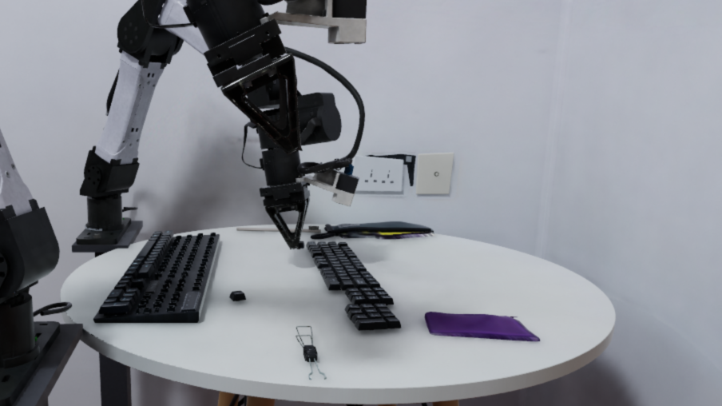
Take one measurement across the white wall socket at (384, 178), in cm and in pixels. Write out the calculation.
Real size ≈ 7.8 cm
Opposite edges: (384, 155), (384, 191)
Apparent size = 191 - 155 = 36 px
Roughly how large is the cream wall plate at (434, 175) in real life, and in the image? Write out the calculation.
Real size ≈ 8.8 cm
Opposite edges: (435, 153), (435, 194)
Apparent size = 194 - 153 = 41 px
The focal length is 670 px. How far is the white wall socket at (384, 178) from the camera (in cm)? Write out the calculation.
Distance = focal length * real size / apparent size = 670 * 7.8 / 36 = 145.2 cm
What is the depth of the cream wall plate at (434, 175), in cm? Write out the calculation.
Distance = focal length * real size / apparent size = 670 * 8.8 / 41 = 143.8 cm
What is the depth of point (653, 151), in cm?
110.2
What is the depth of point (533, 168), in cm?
148.0
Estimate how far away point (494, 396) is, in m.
1.597
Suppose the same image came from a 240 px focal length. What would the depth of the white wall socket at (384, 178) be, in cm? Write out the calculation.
Distance = focal length * real size / apparent size = 240 * 7.8 / 36 = 52.0 cm
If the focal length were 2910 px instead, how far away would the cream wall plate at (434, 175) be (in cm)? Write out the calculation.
Distance = focal length * real size / apparent size = 2910 * 8.8 / 41 = 624.6 cm
